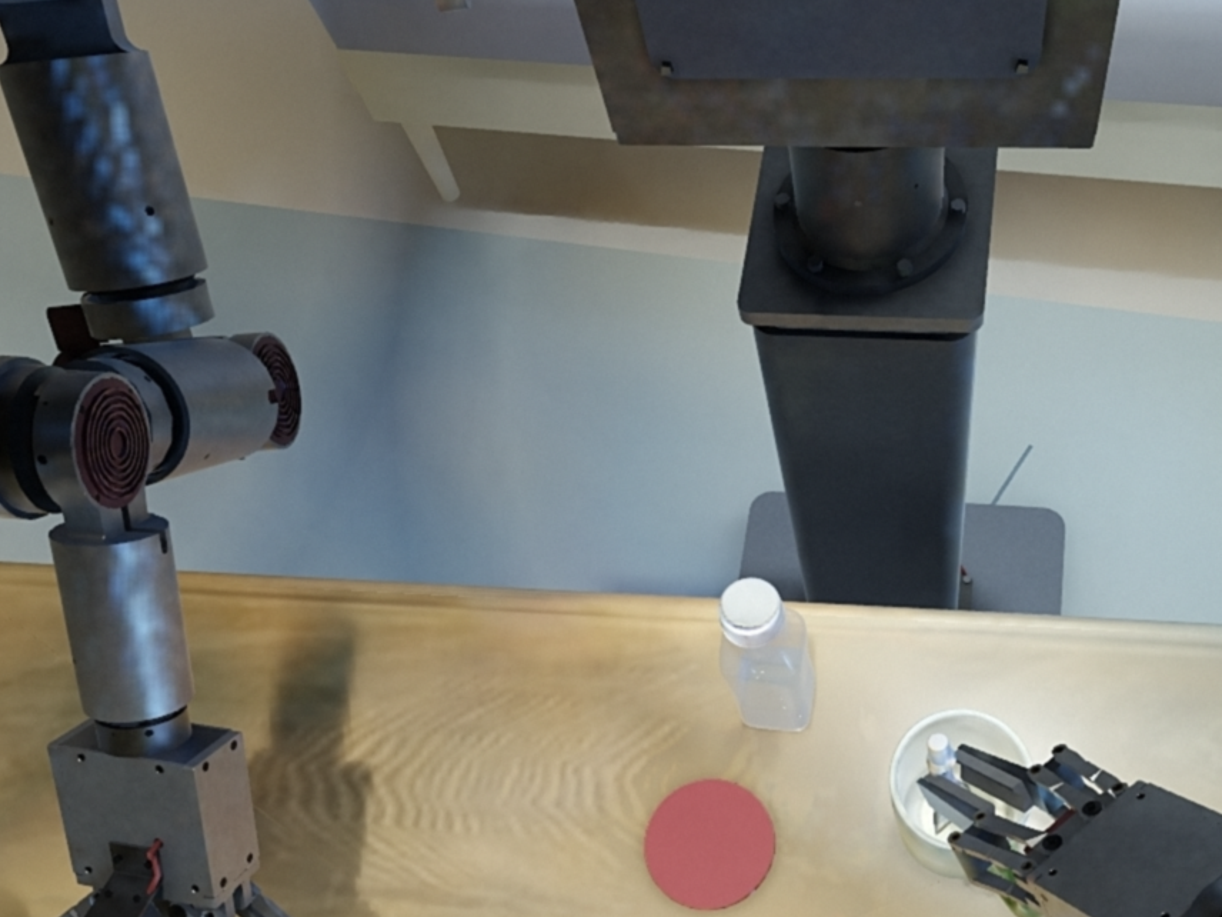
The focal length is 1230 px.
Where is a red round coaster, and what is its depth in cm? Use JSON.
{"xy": [697, 853], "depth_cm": 83.1}
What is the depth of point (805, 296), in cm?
84.6
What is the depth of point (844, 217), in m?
0.797
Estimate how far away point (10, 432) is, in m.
0.520
